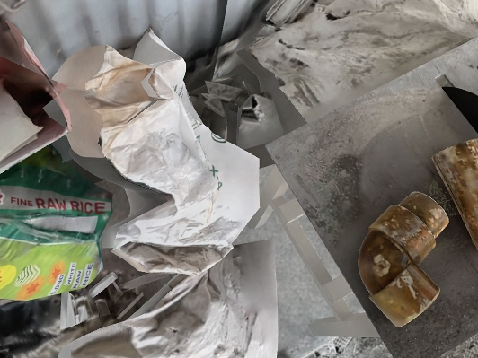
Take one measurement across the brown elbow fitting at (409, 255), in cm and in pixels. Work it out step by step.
Physical size ≈ 18.4 cm
Edge pixels: (369, 296), (448, 217)
Apparent size = √((448 − 369)² + (296 − 217)²) = 112 px
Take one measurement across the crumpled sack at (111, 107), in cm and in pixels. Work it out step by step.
Physical size ≈ 18.8 cm
Edge pixels: (95, 45), (121, 146)
Apparent size = √((121 − 95)² + (146 − 45)²) = 104 px
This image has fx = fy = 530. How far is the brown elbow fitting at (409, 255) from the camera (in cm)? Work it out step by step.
Distance from the camera = focal length × physical size / apparent size = 530 × 18.4 / 112 = 87.1 cm
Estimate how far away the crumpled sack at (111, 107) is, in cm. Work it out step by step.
Distance from the camera = focal length × physical size / apparent size = 530 × 18.8 / 104 = 95.8 cm
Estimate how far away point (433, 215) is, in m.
0.862
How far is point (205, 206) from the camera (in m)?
1.075
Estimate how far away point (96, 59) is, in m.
0.952
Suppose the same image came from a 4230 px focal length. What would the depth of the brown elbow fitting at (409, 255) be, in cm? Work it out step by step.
Distance from the camera = focal length × physical size / apparent size = 4230 × 18.4 / 112 = 694.9 cm
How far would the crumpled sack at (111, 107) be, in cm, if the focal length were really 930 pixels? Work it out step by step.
Distance from the camera = focal length × physical size / apparent size = 930 × 18.8 / 104 = 168.1 cm
